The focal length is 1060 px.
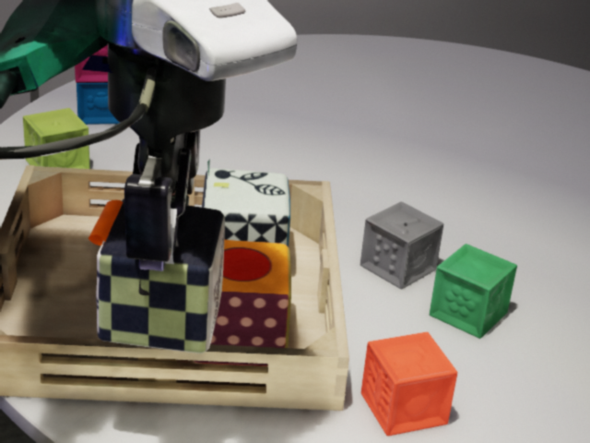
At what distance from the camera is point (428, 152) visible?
49.14 inches

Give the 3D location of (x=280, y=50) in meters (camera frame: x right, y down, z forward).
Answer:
(-0.008, -0.098, 0.605)

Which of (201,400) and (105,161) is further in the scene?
(105,161)

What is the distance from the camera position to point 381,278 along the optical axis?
1.01 m

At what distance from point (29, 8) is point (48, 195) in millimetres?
386

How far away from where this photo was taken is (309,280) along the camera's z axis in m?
0.99

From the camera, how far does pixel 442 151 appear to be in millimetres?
1253

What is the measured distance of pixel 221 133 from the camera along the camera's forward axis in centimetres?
125.3

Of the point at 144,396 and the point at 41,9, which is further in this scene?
the point at 144,396

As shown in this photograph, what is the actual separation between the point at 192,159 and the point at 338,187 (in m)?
0.46

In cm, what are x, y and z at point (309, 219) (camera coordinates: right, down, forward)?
(1.4, -0.2, 104.6)

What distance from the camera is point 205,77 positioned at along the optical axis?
1.920 feet

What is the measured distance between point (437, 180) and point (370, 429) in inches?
16.92

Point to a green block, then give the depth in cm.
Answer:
(466, 283), 92.8 cm

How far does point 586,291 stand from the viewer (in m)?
1.02

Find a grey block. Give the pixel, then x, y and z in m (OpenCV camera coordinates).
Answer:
(402,240), at (0.099, 0.017, 0.975)

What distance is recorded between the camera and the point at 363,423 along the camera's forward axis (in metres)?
0.83

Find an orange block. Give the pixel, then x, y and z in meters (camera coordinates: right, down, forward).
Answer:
[418, 374], at (0.095, 0.117, 0.813)

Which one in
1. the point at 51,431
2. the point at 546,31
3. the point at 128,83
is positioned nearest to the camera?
the point at 128,83

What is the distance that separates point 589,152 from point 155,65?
0.77 metres
